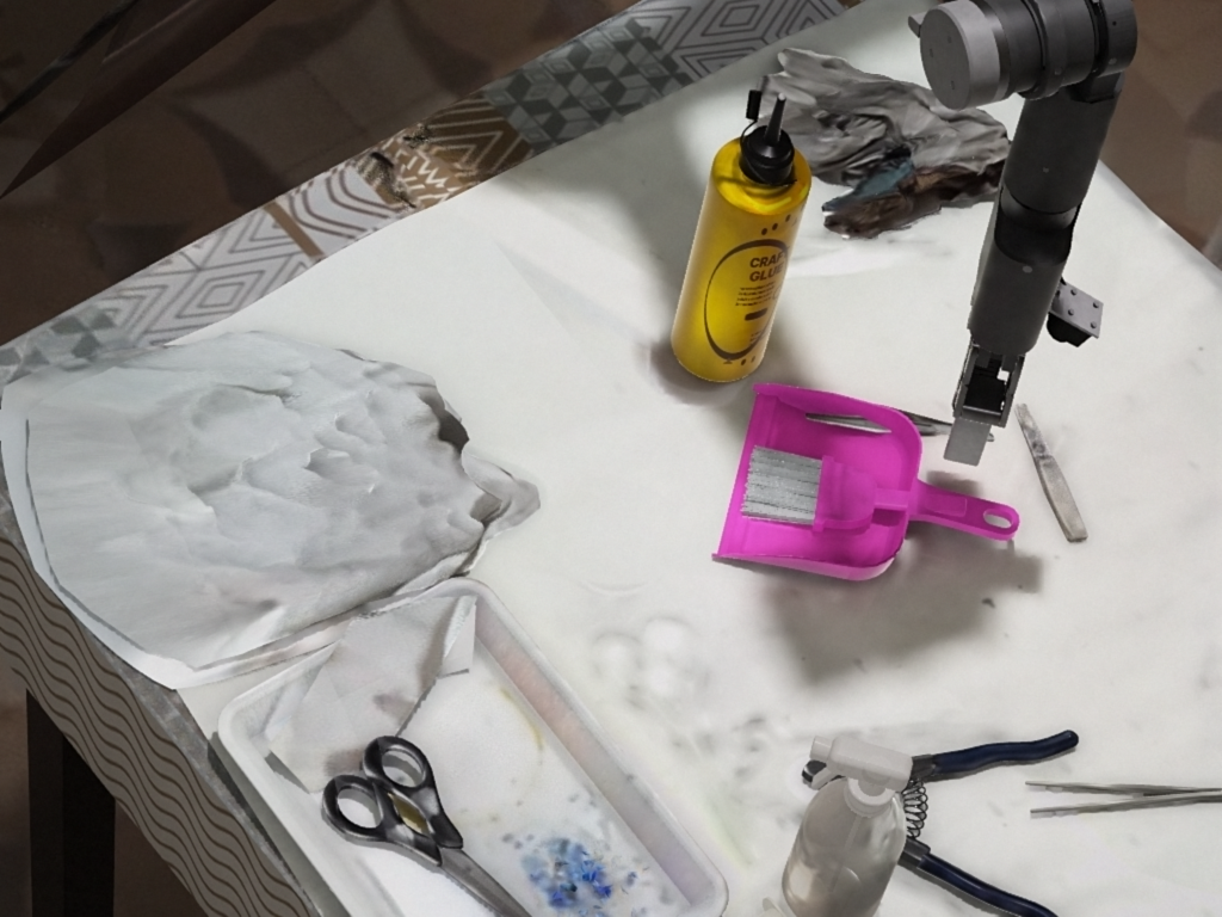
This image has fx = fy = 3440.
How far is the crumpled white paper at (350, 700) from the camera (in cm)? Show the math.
Real size ≈ 14.8 cm
Edges: (284, 763), (463, 595)
Apparent size = sqrt((463 - 284)^2 + (763 - 595)^2) = 245 px
Depth = focal length * real size / apparent size = 3440 * 14.8 / 245 = 207.8 cm
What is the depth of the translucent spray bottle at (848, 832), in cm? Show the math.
Real size ≈ 5.9 cm
Edges: (800, 821), (904, 845)
Apparent size = sqrt((904 - 800)^2 + (845 - 821)^2) = 107 px
Depth = focal length * real size / apparent size = 3440 * 5.9 / 107 = 189.7 cm
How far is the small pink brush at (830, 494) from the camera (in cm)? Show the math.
Real size ≈ 10.0 cm
Edges: (747, 478), (905, 510)
Apparent size = sqrt((905 - 747)^2 + (510 - 478)^2) = 161 px
Depth = focal length * real size / apparent size = 3440 * 10.0 / 161 = 213.7 cm
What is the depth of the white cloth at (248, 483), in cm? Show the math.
Real size ≈ 26.2 cm
Edges: (47, 556), (454, 409)
Apparent size = sqrt((454 - 47)^2 + (556 - 409)^2) = 433 px
Depth = focal length * real size / apparent size = 3440 * 26.2 / 433 = 208.1 cm
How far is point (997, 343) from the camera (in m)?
1.95
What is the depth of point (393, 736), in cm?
200.0
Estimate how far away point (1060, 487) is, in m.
2.18
